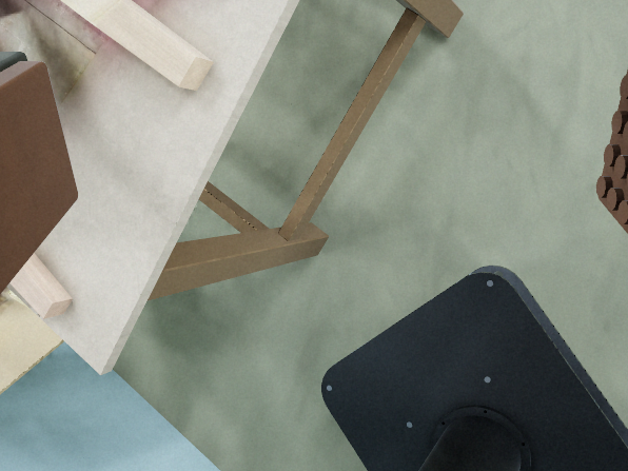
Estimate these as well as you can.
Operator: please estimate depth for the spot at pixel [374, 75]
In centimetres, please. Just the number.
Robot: 137.0
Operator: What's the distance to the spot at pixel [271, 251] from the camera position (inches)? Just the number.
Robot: 56.2
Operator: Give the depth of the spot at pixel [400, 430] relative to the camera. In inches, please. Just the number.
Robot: 49.2
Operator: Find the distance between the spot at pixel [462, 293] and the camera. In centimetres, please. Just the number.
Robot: 116.9
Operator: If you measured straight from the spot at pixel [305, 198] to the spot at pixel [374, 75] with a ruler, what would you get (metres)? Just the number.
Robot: 0.329
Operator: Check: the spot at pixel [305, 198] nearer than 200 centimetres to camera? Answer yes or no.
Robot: yes
